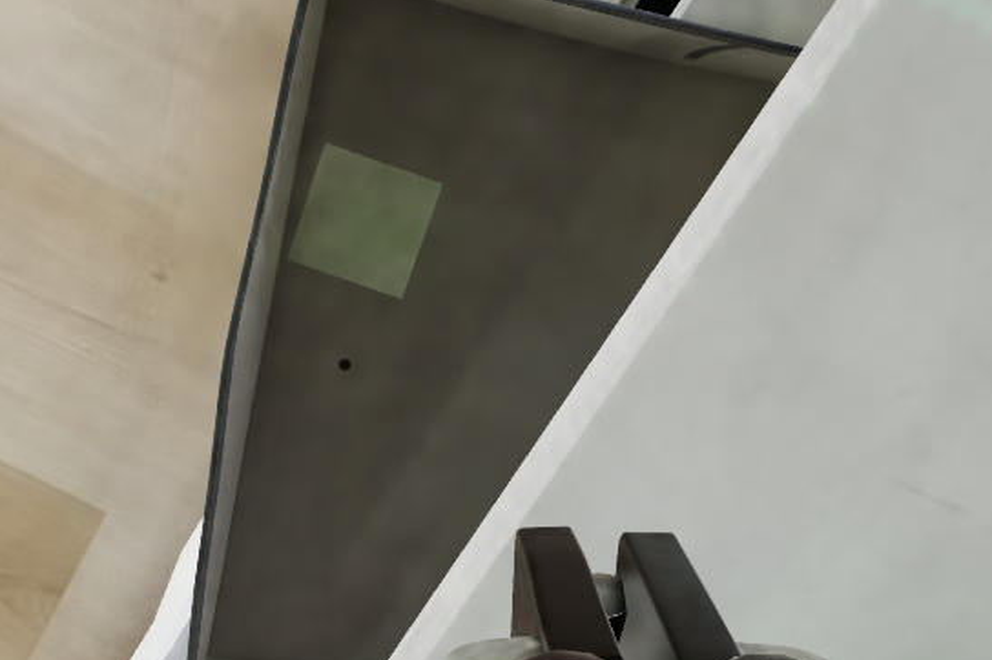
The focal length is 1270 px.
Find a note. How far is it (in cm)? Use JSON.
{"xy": [365, 205], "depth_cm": 50.8}
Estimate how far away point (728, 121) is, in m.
0.50
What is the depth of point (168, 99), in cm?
88.1
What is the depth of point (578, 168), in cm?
50.3
